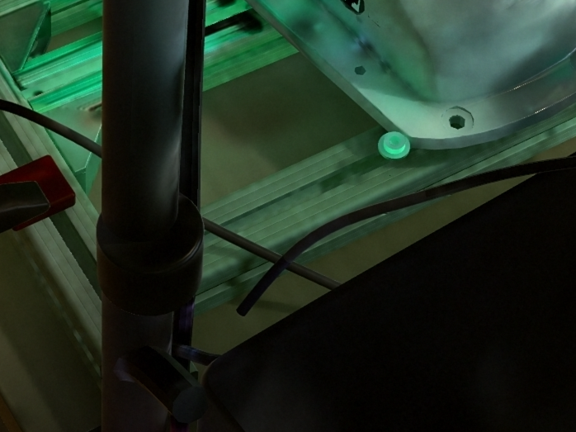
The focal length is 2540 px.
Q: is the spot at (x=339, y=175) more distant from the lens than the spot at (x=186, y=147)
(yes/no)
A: Yes.
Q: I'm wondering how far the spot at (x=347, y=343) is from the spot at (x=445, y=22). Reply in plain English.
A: My estimate is 24.3 cm.
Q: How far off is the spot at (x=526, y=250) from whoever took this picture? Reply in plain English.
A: Around 109.6 cm.
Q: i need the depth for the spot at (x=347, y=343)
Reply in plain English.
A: Depth: 106.8 cm.
